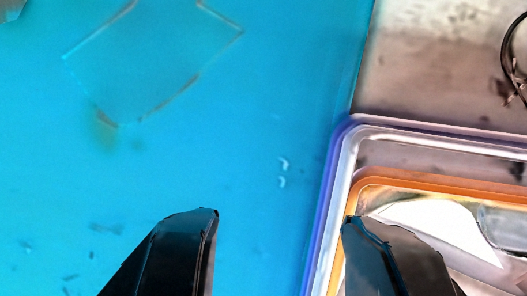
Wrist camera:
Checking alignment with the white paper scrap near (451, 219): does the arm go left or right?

Right

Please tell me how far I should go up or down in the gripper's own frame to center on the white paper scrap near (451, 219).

Down 18 mm

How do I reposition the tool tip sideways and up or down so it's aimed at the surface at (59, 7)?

Left 51 mm / up 29 mm

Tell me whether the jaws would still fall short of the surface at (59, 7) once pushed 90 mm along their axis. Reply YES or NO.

NO

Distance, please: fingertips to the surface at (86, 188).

Roughly 63 mm

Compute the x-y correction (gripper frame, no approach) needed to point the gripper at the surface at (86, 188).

Left 48 mm / down 15 mm

